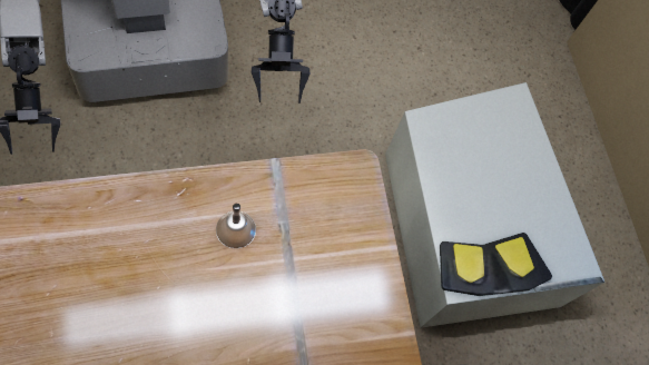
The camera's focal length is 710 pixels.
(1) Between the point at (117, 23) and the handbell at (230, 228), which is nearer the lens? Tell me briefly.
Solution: The handbell at (230, 228), it seems.
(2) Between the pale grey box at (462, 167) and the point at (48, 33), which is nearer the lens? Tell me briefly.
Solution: The pale grey box at (462, 167), it seems.
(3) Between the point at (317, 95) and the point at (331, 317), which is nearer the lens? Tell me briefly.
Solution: The point at (331, 317), it seems.
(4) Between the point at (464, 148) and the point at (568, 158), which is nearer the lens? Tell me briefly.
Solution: The point at (464, 148), it seems.
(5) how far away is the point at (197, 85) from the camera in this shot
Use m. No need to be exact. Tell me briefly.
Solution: About 2.4 m from the camera.
